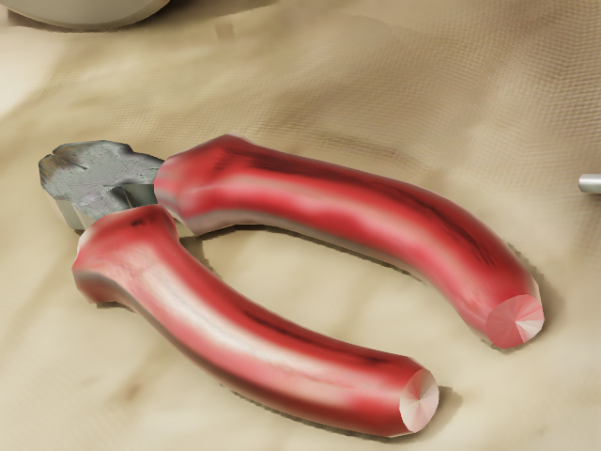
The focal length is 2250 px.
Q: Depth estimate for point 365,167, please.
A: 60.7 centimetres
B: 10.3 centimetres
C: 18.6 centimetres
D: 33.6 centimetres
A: A: 60.7 centimetres
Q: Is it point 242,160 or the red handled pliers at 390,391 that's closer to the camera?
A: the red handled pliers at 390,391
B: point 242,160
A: A: the red handled pliers at 390,391
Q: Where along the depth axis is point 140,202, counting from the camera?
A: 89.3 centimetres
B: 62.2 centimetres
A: B: 62.2 centimetres
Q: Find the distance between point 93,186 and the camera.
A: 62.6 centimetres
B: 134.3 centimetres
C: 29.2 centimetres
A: A: 62.6 centimetres
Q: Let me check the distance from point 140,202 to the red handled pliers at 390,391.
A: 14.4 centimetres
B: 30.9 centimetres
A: A: 14.4 centimetres
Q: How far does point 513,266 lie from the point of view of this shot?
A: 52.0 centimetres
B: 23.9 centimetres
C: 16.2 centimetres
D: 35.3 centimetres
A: A: 52.0 centimetres
